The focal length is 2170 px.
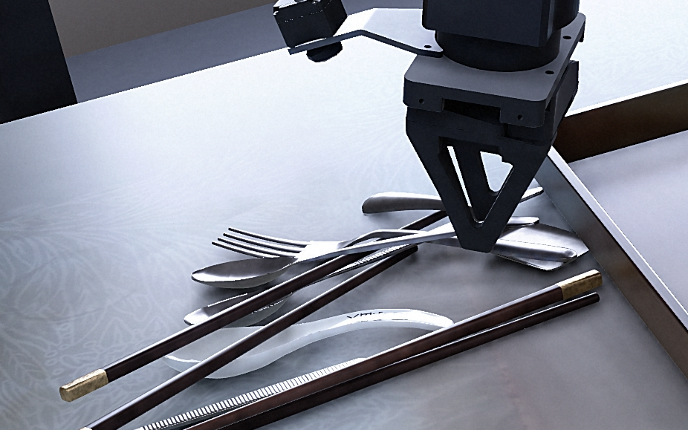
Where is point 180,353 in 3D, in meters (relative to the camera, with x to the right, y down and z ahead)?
(-0.077, 0.065, 1.023)

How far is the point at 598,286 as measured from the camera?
3.324 feet

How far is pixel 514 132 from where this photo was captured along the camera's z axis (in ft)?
3.204

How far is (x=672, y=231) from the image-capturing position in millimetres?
1034

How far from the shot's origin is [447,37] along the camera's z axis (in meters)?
0.980

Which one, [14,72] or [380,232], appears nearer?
[380,232]

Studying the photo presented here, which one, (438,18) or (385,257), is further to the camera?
(385,257)

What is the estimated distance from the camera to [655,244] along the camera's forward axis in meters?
1.025

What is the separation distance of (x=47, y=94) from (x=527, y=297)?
2.231 ft

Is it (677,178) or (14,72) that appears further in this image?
(14,72)

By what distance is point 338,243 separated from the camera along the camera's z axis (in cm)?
110.9

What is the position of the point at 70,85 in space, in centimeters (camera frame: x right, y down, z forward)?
(-20.2, -9.6, 160.5)

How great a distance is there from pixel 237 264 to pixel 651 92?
0.232 meters

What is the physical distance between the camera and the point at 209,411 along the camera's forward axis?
38.53 inches

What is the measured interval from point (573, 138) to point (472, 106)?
14.5cm

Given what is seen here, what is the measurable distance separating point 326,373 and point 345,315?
0.050 m

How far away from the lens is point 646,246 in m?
1.025
